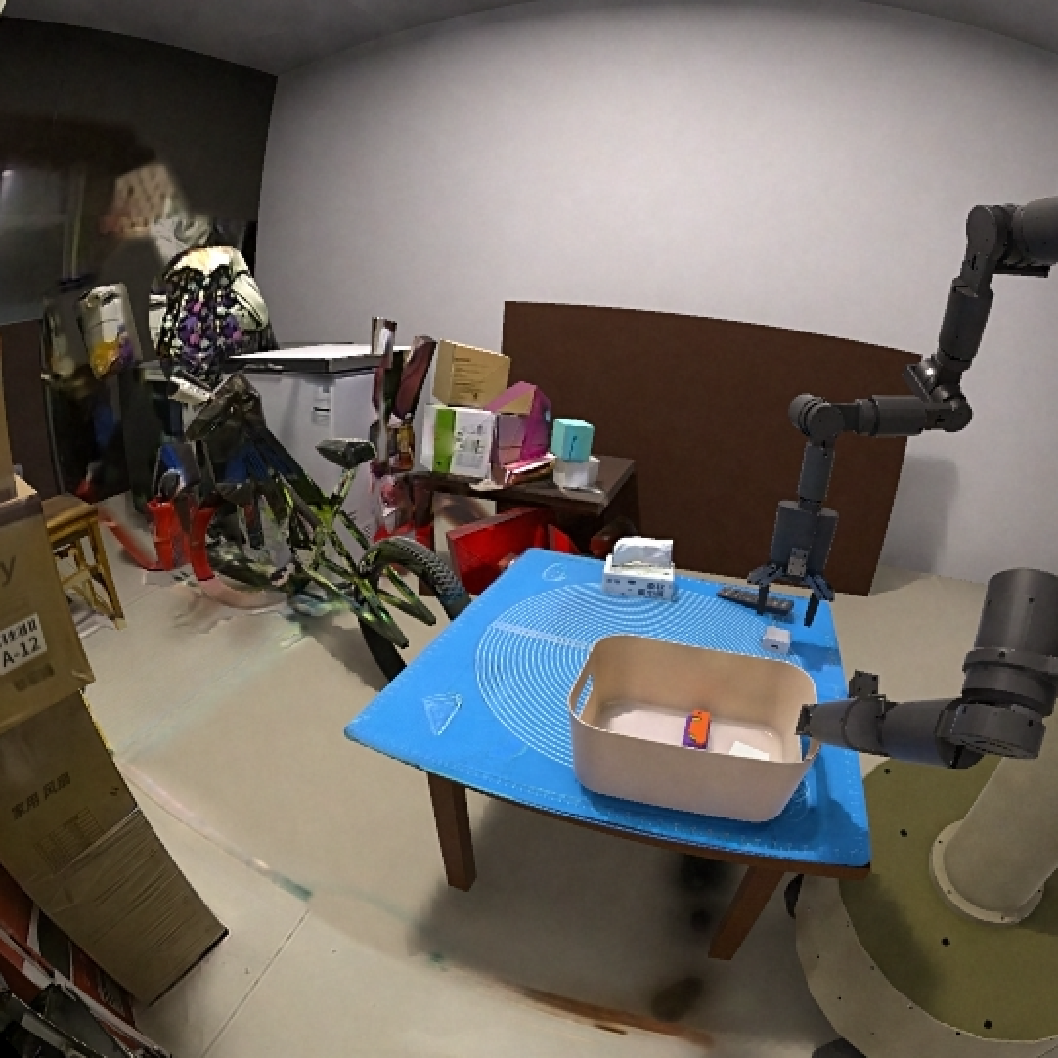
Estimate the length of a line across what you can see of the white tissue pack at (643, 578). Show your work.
Physical span: about 13.5 cm
Endpoints: (602, 573), (672, 582)
Span in the image = sqrt((672 - 602)^2 + (582 - 573)^2) = 71 px
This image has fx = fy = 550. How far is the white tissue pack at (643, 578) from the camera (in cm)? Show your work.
Depth = focal length * physical span / span in the image = 550 * 13.5 / 71 = 104.6 cm
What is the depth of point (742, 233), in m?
2.131
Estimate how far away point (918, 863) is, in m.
0.542
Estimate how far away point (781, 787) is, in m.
0.514
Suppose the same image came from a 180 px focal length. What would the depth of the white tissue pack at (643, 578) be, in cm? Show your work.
Depth = focal length * physical span / span in the image = 180 * 13.5 / 71 = 34.2 cm
